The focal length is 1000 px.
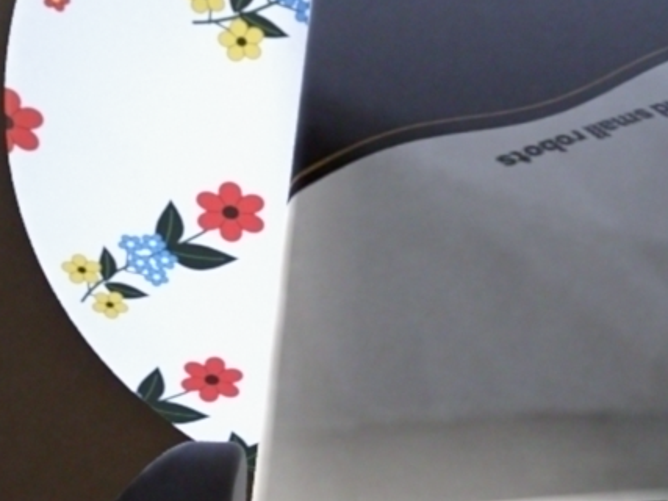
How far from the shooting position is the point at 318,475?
0.114 ft

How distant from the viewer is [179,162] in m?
0.09

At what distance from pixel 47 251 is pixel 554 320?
2.83 inches

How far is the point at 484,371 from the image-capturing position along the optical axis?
0.123 feet

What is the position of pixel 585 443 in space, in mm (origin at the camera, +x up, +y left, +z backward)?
(-7, -9, -34)

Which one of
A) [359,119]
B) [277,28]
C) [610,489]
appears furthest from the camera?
[277,28]

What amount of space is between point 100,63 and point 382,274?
0.05m

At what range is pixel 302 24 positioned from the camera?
8.5 centimetres

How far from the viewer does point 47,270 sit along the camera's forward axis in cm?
10.2

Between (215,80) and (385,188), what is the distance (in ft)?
0.14

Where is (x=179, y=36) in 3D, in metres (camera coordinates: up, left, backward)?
(0.018, 0.013, -0.086)

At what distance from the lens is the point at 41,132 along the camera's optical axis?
0.09 meters

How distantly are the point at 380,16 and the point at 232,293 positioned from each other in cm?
4.6

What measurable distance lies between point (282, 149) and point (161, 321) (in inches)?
1.00

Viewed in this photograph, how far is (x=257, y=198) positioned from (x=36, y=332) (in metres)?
0.04

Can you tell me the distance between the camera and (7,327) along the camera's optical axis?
0.378 feet

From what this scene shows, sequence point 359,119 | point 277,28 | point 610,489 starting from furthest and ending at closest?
point 277,28 > point 359,119 > point 610,489

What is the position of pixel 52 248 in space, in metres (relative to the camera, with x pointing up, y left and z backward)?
(0.000, 0.028, -0.100)

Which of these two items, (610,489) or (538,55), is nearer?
(610,489)

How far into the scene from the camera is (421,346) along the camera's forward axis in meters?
0.04

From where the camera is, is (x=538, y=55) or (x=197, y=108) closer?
(x=538, y=55)

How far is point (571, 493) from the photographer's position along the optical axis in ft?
0.11

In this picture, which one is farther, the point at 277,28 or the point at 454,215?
the point at 277,28
